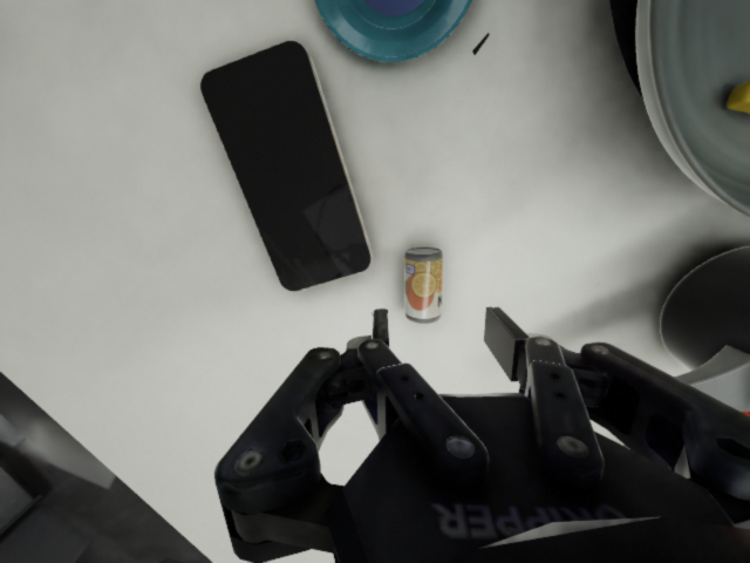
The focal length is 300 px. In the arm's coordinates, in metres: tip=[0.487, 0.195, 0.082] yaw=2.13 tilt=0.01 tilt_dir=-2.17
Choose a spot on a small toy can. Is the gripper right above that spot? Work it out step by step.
Small toy can: at (429, 280)
Where the gripper would land: (424, 297)
Offset right in the picture ≈ 0.004 m
Offset up in the picture ≈ 0.012 m
Picture right, in the arm's axes = (cos(yaw), sin(yaw)) = (cos(2.13), sin(2.13)) = (-0.531, 0.848)
Picture up, in the arm's axes = (-sin(yaw), cos(yaw)) = (-0.848, -0.531)
Move = offset right * picture right + offset up * picture up = 0.004 * (-0.531, 0.848) + 0.012 * (-0.848, -0.531) = (-0.012, -0.003) m
Target = tip + move = (0.487, 0.195) + (-0.012, -0.003) = (0.475, 0.192) m
Distance to move = sqrt((-0.012)^2 + (-0.003)^2) = 0.012 m
Lined up (within 0.02 m)? 0.012 < 0.02, so yes
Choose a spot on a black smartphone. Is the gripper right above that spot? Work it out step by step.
Black smartphone: at (270, 163)
Where the gripper would land: (424, 297)
Offset right in the picture ≈ -0.101 m
Offset up in the picture ≈ 0.091 m
Picture right, in the arm's axes = (cos(yaw), sin(yaw)) = (cos(2.13), sin(2.13)) = (-0.531, 0.848)
Picture up, in the arm's axes = (-sin(yaw), cos(yaw)) = (-0.848, -0.531)
Move = offset right * picture right + offset up * picture up = -0.101 * (-0.531, 0.848) + 0.091 * (-0.848, -0.531) = (-0.024, -0.134) m
Target = tip + move = (0.487, 0.195) + (-0.024, -0.134) = (0.463, 0.061) m
Distance to move = sqrt((-0.024)^2 + (-0.134)^2) = 0.136 m
Lined up (within 0.02 m)? 0.136 >= 0.02, so no
